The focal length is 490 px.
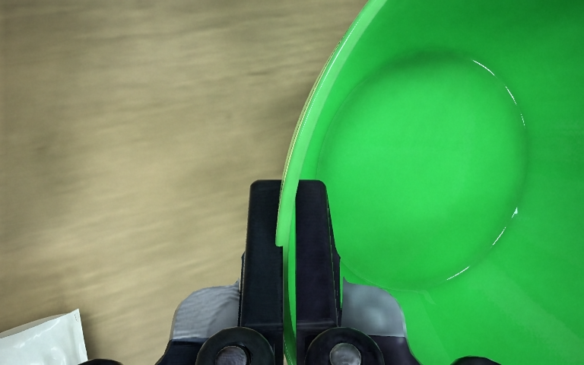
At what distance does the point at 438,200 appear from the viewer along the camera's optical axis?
18.1 centimetres

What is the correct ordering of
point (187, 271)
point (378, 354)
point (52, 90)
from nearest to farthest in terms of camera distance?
point (378, 354)
point (52, 90)
point (187, 271)

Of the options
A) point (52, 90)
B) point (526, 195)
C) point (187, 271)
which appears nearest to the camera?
point (52, 90)

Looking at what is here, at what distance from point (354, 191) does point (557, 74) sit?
81mm

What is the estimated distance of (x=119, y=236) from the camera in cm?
15.6

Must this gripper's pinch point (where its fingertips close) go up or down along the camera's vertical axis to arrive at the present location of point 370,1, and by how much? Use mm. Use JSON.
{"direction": "up", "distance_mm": 38}

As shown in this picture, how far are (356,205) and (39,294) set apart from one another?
0.105m

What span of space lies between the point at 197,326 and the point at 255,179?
0.088 metres

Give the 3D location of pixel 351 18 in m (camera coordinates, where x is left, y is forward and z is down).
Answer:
(-0.020, 0.166, -0.056)

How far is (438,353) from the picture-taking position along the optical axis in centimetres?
16.9

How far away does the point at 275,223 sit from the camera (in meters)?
0.096

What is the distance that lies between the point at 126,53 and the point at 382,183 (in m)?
0.093

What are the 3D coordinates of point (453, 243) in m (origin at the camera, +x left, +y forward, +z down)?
(-0.062, 0.188, 0.024)

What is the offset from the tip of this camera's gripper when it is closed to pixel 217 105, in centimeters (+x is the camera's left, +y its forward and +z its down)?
(2.3, 4.4, -3.1)

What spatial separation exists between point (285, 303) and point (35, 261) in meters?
0.094

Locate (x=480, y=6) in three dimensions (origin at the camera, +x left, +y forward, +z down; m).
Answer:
(-0.058, 0.149, -0.054)

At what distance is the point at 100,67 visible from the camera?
0.144m

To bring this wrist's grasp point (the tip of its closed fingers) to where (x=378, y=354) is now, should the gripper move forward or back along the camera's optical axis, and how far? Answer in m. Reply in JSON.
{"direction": "back", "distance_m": 0.040}

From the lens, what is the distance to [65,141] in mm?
145

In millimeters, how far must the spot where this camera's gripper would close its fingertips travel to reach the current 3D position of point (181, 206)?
59

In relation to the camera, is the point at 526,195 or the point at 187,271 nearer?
the point at 187,271

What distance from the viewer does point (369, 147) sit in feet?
0.546

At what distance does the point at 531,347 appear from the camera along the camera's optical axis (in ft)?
0.565

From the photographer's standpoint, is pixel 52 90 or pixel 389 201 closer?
pixel 52 90

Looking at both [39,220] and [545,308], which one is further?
[545,308]

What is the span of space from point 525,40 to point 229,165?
0.351 feet

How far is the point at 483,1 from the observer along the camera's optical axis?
0.480 ft
